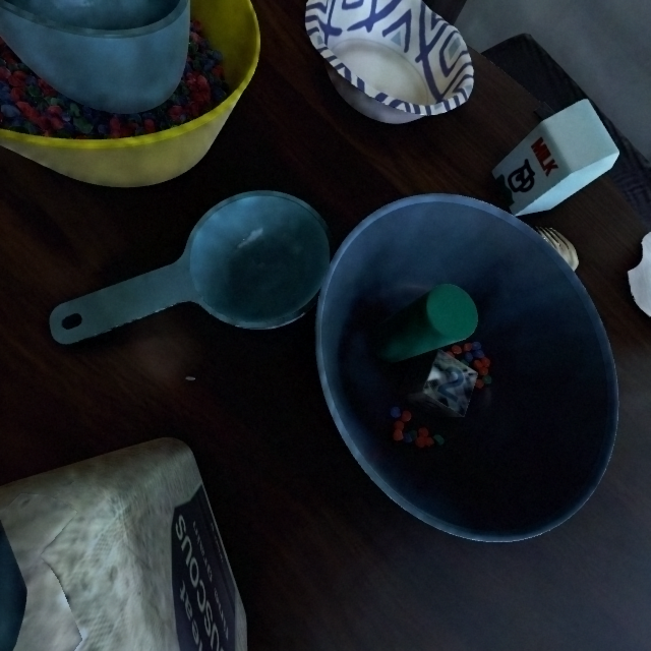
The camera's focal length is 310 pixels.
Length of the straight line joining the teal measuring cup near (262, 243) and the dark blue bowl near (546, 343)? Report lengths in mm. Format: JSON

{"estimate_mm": 194}

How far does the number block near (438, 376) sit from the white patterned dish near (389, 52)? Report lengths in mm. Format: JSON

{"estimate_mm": 318}

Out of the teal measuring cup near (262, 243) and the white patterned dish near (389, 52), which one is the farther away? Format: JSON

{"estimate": "white patterned dish"}

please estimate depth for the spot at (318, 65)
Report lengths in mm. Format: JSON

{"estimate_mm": 272}

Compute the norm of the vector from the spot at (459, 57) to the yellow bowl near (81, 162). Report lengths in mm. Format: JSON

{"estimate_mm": 313}

